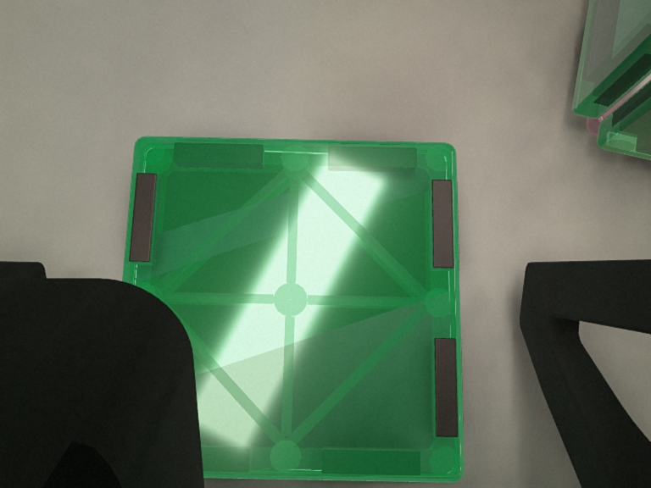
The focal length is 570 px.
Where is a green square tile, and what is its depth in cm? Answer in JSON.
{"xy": [274, 278], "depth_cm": 12.5}
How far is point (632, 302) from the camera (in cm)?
7.9
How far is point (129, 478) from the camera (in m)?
0.028
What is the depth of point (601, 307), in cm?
8.7
